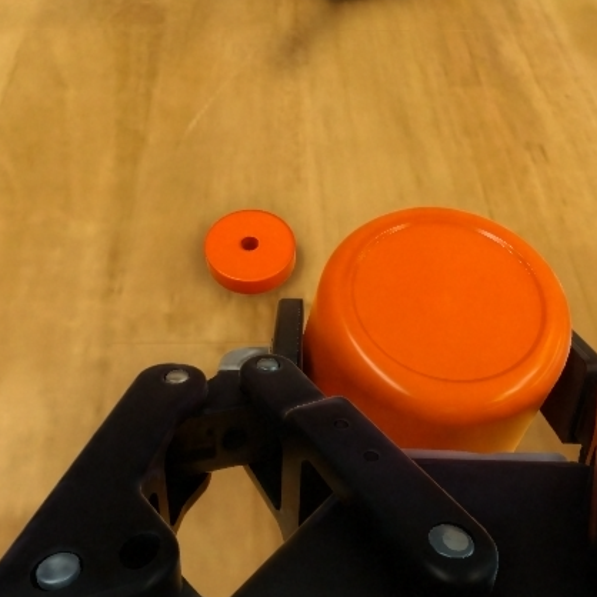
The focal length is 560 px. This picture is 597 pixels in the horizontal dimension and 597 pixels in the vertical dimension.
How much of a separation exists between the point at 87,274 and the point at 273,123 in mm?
118

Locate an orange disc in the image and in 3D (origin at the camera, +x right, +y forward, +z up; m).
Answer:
(260,237), at (-0.015, 0.226, 0.024)

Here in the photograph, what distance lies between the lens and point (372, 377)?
11.3cm

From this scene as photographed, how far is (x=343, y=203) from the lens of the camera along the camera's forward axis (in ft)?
0.823

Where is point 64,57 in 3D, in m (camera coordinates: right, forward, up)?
(-0.125, 0.305, 0.129)

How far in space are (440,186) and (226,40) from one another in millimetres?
151

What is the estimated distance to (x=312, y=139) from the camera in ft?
0.897

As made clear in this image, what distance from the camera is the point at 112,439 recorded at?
92mm

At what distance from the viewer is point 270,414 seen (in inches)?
4.04

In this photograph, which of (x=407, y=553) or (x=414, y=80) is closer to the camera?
(x=407, y=553)

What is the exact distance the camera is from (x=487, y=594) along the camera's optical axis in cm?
6.7

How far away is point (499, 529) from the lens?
0.259 feet

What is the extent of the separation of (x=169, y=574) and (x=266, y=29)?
12.39 inches

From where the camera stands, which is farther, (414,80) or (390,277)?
(414,80)

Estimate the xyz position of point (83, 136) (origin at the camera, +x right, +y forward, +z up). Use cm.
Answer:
(-10.3, 27.2, 7.8)

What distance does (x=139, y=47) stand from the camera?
31.1 centimetres

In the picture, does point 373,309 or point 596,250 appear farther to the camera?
point 596,250

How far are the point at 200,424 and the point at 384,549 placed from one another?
0.049 meters
